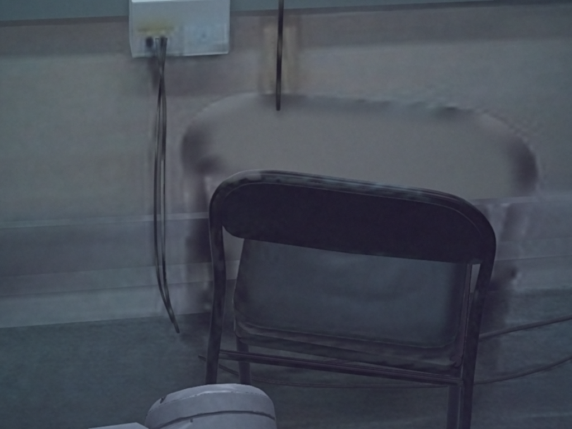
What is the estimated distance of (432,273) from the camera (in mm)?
2955

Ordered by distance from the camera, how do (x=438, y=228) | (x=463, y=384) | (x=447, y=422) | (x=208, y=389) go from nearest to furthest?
(x=208, y=389) < (x=438, y=228) < (x=463, y=384) < (x=447, y=422)

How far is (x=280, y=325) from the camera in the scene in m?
2.850

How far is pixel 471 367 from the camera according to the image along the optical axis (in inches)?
110.55

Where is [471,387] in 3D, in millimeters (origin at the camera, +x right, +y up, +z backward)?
(295, -277, -2837)

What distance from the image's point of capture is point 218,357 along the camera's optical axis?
2.897 m

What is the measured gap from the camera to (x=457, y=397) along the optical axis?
118.12 inches

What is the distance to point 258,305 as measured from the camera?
113.59 inches

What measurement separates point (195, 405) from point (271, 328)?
5.010 ft

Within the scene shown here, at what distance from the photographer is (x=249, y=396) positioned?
134.3 centimetres

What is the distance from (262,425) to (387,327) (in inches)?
59.64

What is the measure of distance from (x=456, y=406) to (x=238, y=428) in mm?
1760

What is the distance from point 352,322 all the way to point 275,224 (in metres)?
0.249

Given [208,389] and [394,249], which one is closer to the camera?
[208,389]

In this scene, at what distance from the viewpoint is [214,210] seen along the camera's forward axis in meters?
2.703

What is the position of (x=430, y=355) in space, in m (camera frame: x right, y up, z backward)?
(0.232, -0.226, -2.844)

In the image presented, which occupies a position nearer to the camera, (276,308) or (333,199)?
(333,199)

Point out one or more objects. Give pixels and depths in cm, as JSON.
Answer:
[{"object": "folding chair", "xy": [376, 291], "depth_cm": 291.5}]
